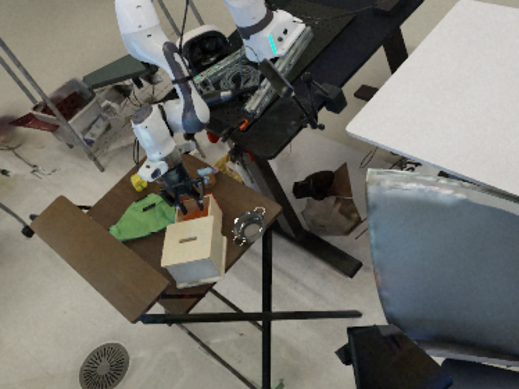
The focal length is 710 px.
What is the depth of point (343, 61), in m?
2.318
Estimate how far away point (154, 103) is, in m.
2.008
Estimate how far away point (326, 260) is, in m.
2.746
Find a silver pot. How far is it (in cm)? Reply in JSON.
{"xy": [254, 221], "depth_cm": 211.0}
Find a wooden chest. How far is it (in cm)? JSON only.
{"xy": [194, 267], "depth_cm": 198.8}
